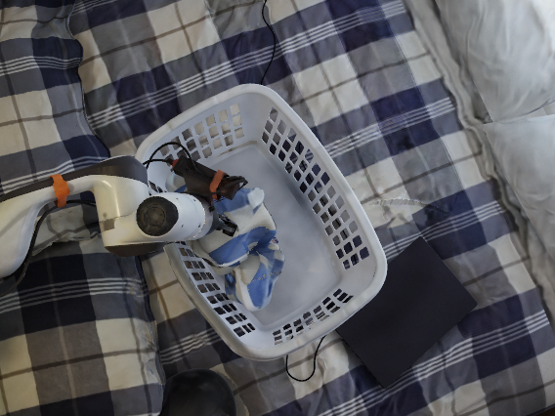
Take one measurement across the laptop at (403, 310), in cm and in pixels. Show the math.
True size ≈ 33.7 cm
Opposite edges: (355, 354), (449, 269)
Size in pixels = √((449 − 355)² + (354 − 269)²) = 127 px
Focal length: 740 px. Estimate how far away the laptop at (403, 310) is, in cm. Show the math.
Depth = focal length × true size / size in pixels = 740 × 33.7 / 127 = 196.4 cm
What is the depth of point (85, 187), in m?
1.298
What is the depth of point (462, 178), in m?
1.991
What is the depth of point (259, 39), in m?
2.011
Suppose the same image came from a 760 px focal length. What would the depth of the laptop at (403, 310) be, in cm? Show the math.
Depth = focal length × true size / size in pixels = 760 × 33.7 / 127 = 201.7 cm
